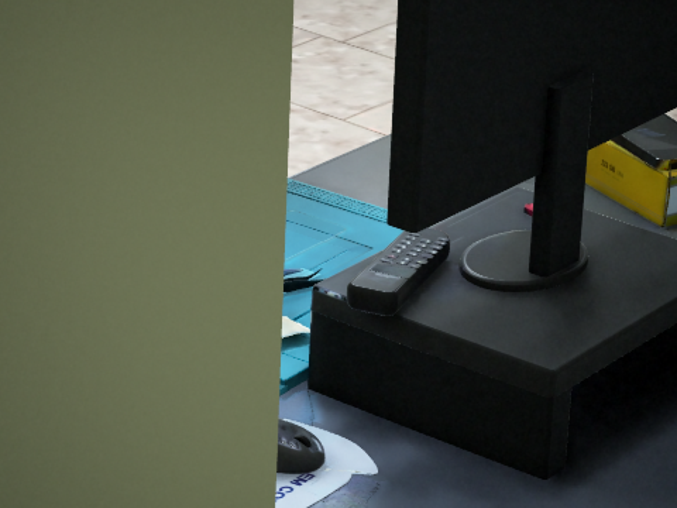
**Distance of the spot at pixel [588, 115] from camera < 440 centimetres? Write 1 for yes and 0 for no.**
1

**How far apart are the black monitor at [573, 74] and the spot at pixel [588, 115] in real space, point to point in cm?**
4

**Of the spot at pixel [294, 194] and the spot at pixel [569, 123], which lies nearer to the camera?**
spot at pixel [569, 123]

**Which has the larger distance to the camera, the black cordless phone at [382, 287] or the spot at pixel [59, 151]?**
black cordless phone at [382, 287]

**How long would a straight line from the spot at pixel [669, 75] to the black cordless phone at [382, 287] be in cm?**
38

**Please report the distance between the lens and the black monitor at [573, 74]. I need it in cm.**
267

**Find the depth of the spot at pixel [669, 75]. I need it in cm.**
281

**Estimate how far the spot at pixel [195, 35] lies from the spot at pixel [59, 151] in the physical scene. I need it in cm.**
14

